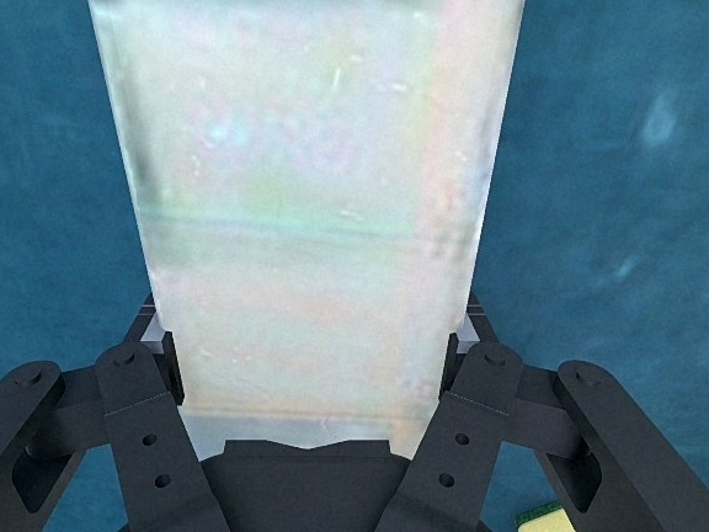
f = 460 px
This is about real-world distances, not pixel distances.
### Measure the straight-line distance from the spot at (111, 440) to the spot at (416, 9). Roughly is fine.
Somewhere around 9 cm.

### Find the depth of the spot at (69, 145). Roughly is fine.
19 cm or so.

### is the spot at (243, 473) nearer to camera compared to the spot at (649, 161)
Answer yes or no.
Yes

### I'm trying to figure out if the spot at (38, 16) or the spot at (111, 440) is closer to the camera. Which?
The spot at (111, 440), by the look of it.

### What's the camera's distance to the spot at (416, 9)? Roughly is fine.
8 cm from the camera.

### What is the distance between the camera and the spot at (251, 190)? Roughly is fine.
It's roughly 9 cm from the lens.

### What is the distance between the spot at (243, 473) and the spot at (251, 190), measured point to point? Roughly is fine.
Just about 5 cm.

